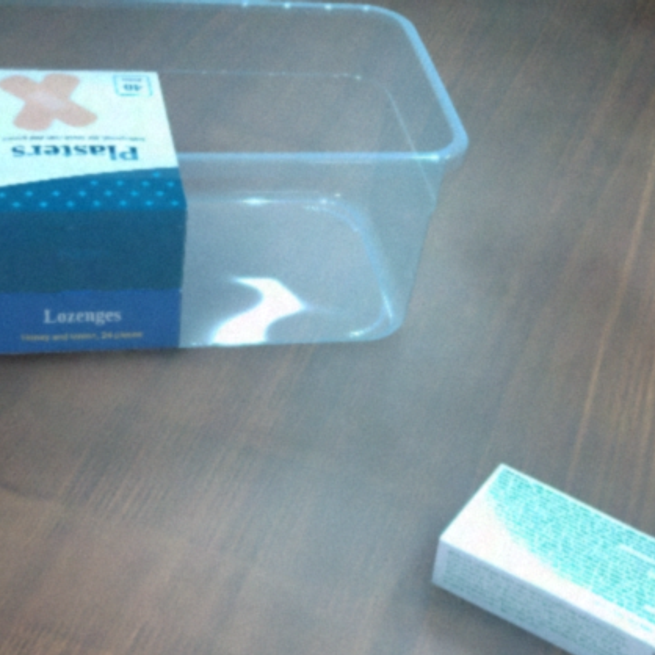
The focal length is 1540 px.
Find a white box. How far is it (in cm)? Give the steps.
Position in the image: (517, 550)
Edge pixels: (574, 654), (636, 529)
Apparent size = sqrt((636 - 574)**2 + (654 - 529)**2) = 140 px
Actual size ~ 5.2 cm
Distance = focal length * actual size / apparent size = 1540 * 5.2 / 140 = 57.2 cm
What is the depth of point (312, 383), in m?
0.639
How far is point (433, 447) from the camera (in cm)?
62.0
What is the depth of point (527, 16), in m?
0.937
